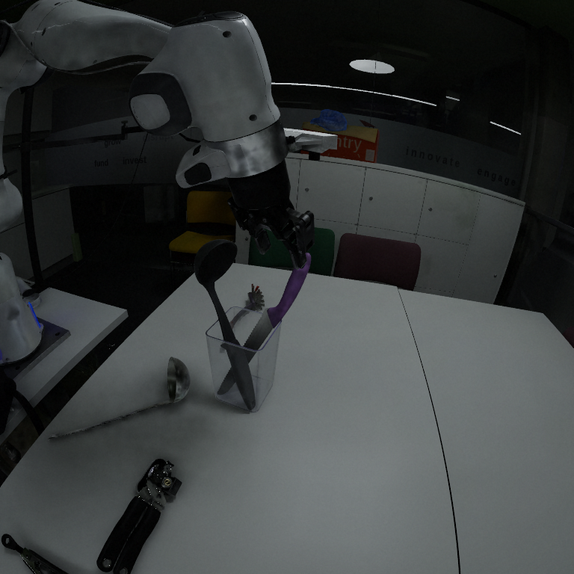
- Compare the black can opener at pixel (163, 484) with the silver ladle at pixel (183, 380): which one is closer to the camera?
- the black can opener
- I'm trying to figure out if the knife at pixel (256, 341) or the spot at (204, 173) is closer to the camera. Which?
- the spot at (204, 173)
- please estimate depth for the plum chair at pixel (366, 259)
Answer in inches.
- 62.1 inches
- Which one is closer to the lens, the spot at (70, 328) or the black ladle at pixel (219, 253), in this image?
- the black ladle at pixel (219, 253)
